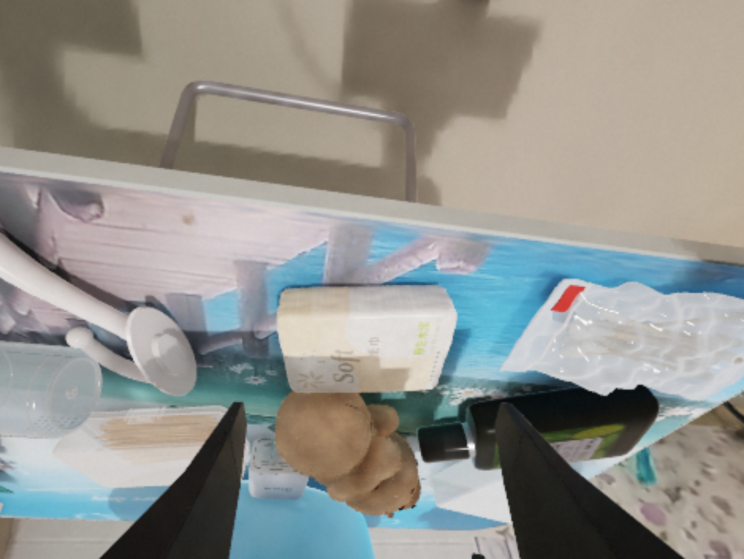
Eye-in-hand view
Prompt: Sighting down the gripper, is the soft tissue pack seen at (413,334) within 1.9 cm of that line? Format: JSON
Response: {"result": false}

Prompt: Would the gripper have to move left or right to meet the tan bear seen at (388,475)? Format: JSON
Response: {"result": "right"}

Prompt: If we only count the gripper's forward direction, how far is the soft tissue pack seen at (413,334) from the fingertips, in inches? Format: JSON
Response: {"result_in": 0.7}

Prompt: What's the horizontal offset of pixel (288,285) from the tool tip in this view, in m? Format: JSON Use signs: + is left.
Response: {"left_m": 0.032}

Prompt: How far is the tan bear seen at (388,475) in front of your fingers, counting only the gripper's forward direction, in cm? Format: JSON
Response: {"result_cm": 2.2}

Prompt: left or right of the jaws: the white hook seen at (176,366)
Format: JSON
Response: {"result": "left"}

